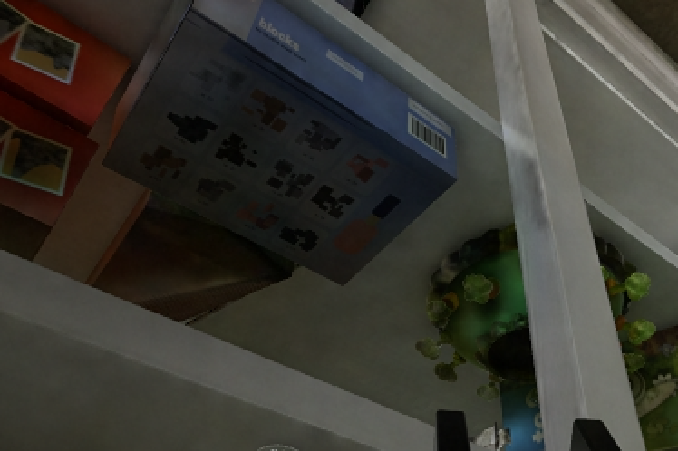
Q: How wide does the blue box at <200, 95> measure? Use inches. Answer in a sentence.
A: The breadth of the blue box at <200, 95> is about 7.9 inches.
